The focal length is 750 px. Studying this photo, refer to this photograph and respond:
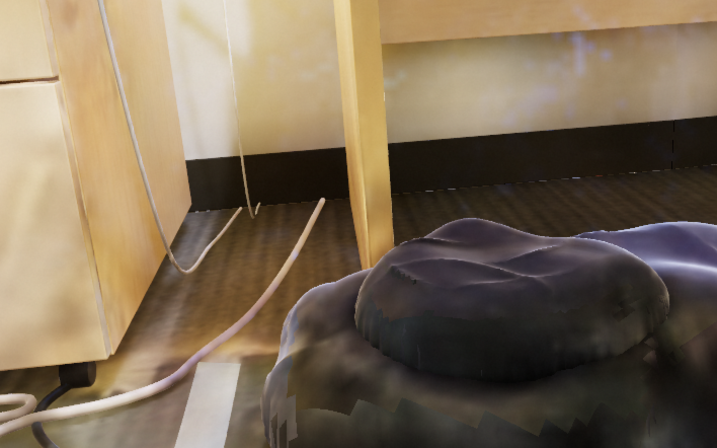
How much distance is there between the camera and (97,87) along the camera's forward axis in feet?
2.71

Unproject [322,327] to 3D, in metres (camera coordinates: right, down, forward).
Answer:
(-0.029, 0.085, 0.617)

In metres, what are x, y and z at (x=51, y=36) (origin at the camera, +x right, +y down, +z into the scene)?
(-0.280, -0.171, 0.699)

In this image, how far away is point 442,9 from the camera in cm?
123.0

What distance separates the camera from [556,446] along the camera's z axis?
503 mm

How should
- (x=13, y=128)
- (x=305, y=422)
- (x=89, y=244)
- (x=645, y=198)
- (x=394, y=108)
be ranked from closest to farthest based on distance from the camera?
(x=305, y=422) < (x=13, y=128) < (x=89, y=244) < (x=645, y=198) < (x=394, y=108)

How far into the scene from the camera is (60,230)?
740mm

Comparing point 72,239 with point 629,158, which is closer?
point 72,239

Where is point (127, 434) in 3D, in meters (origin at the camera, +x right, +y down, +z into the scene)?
(-0.221, 0.202, 0.741)

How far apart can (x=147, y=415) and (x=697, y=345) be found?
524 mm

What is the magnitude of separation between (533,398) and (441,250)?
151 mm

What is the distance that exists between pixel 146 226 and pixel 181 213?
239mm

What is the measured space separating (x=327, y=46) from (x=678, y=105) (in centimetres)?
69.0

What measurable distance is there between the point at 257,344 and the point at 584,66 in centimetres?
85.7

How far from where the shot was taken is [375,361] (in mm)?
563

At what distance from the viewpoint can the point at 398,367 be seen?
55.6cm

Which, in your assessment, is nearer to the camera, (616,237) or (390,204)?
(616,237)

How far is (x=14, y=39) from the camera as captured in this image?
684 mm

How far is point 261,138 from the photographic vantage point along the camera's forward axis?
1.40 m

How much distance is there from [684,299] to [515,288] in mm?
146

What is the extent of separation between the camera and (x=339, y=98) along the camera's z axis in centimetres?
138.1

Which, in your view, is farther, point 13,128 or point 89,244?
point 89,244

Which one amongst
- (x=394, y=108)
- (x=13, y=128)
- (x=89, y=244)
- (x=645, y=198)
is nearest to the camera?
(x=13, y=128)
